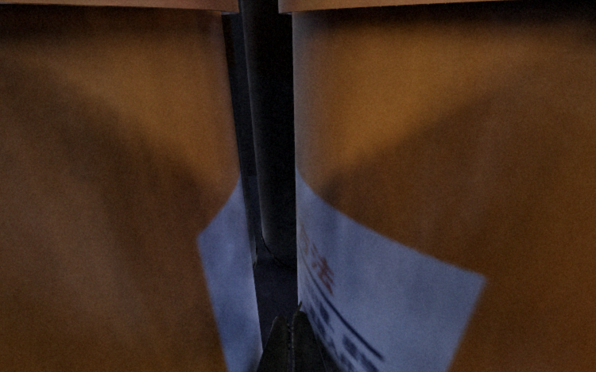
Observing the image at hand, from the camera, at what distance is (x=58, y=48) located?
0.022 metres

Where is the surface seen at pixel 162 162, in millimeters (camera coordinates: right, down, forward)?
(-16, -3, 34)

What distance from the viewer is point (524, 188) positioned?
0.030 metres

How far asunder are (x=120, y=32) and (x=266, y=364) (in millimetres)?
73

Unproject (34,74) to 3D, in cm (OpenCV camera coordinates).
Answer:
(-1.9, -0.8, 2.1)

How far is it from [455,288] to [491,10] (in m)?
0.033

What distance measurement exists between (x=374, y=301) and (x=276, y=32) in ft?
0.467

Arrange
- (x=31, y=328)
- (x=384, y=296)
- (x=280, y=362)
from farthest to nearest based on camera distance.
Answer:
(x=280, y=362)
(x=384, y=296)
(x=31, y=328)

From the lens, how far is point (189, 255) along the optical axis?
4.1 cm

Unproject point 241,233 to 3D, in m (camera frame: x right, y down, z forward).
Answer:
(-0.012, 0.010, 0.064)

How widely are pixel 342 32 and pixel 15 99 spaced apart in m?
0.037

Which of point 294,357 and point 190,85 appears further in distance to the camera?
point 294,357

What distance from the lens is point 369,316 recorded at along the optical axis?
0.183 ft

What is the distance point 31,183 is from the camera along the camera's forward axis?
2.3 centimetres

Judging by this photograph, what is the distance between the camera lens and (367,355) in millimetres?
61

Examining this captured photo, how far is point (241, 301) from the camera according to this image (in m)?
0.065

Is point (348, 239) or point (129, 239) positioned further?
point (348, 239)

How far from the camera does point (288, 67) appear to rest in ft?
0.513

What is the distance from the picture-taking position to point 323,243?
0.209ft

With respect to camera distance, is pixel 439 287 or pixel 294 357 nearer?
pixel 439 287

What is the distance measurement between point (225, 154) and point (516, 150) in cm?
4.1

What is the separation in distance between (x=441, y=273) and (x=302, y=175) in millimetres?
37

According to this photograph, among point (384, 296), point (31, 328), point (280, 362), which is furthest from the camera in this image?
point (280, 362)
